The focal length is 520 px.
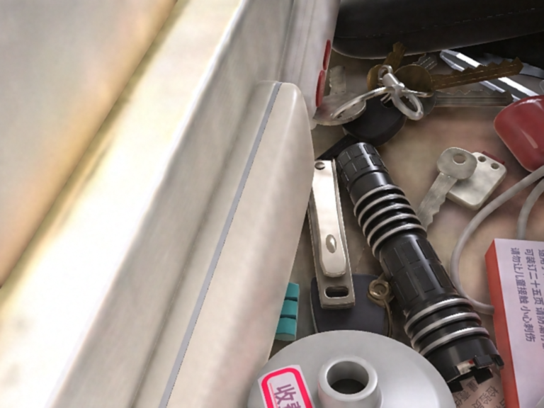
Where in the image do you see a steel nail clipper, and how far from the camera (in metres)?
[326, 221], 0.192 metres

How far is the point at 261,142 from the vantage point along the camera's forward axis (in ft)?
0.534

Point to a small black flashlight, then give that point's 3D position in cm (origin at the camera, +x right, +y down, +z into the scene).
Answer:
[435, 334], at (5.0, 4.0, 15.7)

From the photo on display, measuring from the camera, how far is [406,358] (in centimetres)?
14.3

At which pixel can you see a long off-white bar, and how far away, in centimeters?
[265, 197], 15.0 centimeters

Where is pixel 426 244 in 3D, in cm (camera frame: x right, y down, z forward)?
(5.3, 1.4, 17.7)

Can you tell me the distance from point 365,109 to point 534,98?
0.225ft

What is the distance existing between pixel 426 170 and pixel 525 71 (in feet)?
0.273

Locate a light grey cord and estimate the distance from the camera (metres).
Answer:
[465, 232], 0.197 metres

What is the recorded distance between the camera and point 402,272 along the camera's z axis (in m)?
0.173

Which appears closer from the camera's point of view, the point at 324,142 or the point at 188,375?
the point at 188,375

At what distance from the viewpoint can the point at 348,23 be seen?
238 millimetres

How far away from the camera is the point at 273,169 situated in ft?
0.511

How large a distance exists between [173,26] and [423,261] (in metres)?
0.107

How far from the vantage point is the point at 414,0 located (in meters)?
0.233

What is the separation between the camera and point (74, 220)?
0.346ft

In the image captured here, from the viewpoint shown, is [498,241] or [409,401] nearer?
[409,401]

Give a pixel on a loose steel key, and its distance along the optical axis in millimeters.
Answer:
(444, 181), 208 millimeters

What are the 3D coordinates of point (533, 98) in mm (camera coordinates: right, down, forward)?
(108, -44, 213)

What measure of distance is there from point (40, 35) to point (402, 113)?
0.155 m

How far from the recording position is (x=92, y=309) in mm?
94

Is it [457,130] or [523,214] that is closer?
[523,214]
